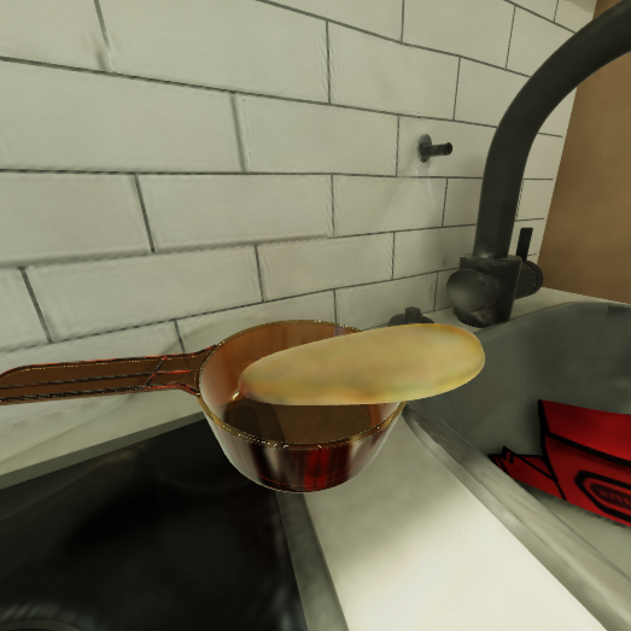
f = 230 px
For the log: distance between the yellow oblong toy food near <416, 363> and the tap lever near <525, 231> (metres)?
Answer: Around 0.193 meters.
Say whether the tap lever near <525, 231> sits closer to the lens than the yellow oblong toy food near <416, 363> does. Yes or no?
Answer: No.
What's the camera's distance to the spot at pixel <332, 548> (metres)?
Answer: Around 0.073 meters.
quick check: the spot at pixel <405, 408> or the spot at pixel <503, 91> closer to cam?
Answer: The spot at pixel <405, 408>.
Estimate the distance between the camera and the spot at pixel <114, 418>. (in metres)
Answer: Around 0.120 meters.
